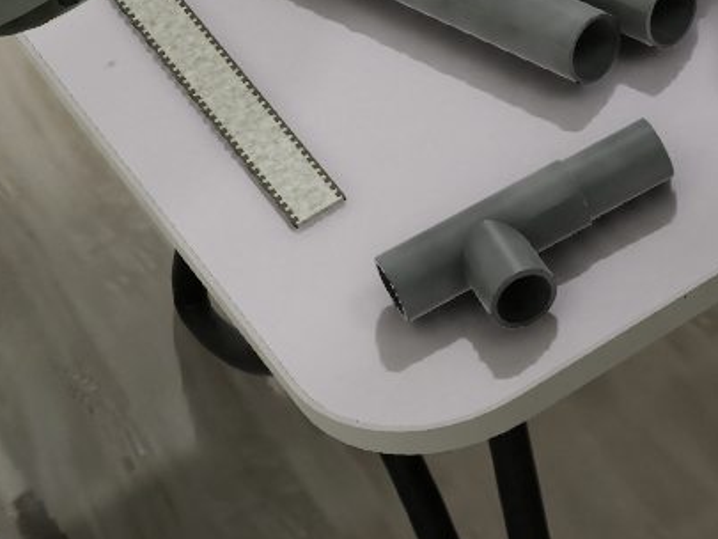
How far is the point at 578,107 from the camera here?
1.419 meters

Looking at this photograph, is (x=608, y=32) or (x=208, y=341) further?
(x=208, y=341)

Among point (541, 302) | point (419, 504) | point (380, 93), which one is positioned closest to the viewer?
point (541, 302)

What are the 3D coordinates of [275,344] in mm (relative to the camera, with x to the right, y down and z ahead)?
(-29, 26, 1382)

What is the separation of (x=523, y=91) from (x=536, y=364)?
13.2cm

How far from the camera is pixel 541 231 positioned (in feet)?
4.464

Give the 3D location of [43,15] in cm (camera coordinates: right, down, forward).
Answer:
(-8.2, -6.6, 104.5)

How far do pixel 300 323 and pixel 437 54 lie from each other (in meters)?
0.131

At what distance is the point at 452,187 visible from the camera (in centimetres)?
141.0

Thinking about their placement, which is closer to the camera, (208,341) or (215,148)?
(215,148)

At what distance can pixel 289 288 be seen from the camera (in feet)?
4.590

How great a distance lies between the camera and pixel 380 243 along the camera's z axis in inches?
55.16

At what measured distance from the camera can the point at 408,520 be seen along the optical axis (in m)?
1.568

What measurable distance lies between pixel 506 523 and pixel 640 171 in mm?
174

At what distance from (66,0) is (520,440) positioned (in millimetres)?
460

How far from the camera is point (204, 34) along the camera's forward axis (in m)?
1.499

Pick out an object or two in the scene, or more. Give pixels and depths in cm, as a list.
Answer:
- flat pale strip [167,20]: 151.1 cm

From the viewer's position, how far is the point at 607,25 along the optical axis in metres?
1.424
